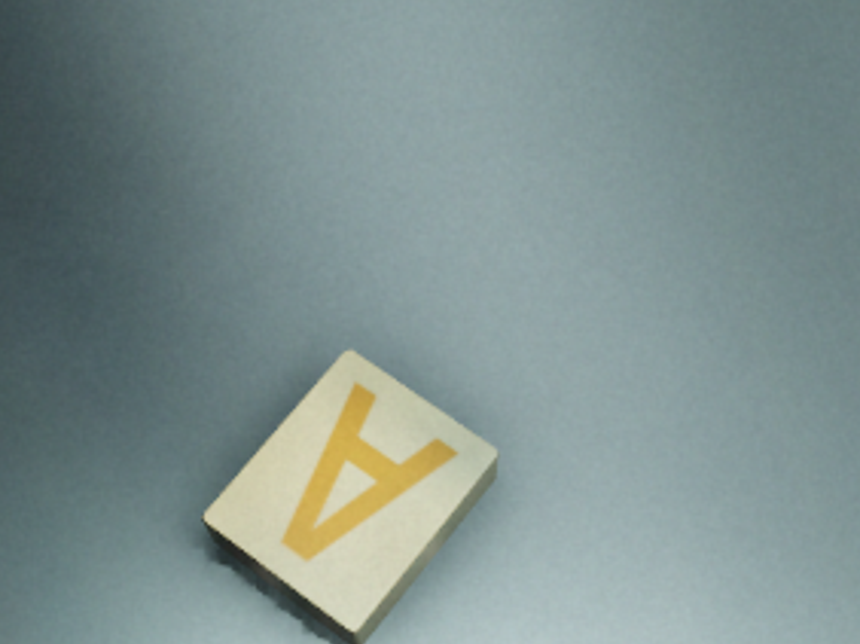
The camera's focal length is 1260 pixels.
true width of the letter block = 3.0 centimeters
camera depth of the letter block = 18.1 centimeters
